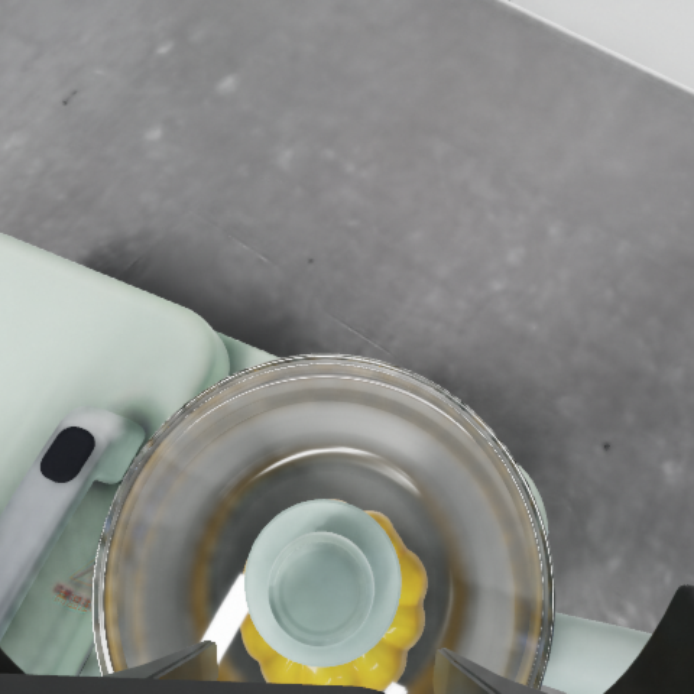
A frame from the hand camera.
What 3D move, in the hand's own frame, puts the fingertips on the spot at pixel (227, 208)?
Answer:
8.2 cm left, then 5.3 cm up, then 32.1 cm forward.
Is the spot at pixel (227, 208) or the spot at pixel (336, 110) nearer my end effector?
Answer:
The spot at pixel (227, 208).
